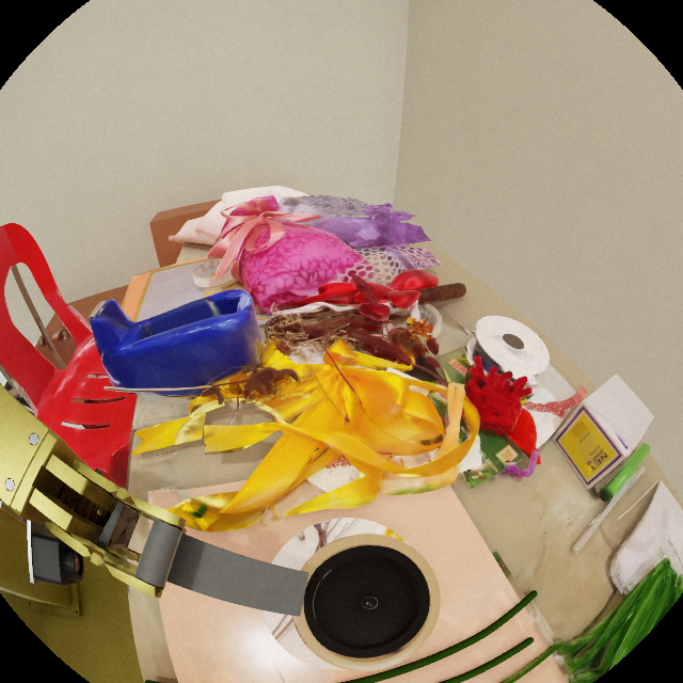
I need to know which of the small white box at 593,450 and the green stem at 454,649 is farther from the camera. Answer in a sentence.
The small white box, it's more distant.

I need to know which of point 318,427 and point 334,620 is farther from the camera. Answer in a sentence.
Point 318,427, it's more distant.

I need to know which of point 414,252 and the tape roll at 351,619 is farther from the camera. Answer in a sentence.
Point 414,252, it's more distant.

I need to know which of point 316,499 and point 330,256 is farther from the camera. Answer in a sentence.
Point 330,256, it's more distant.

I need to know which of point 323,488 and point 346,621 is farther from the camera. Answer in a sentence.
Point 323,488, it's more distant.

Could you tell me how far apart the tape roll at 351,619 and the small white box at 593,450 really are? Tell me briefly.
About 27.6 centimetres.

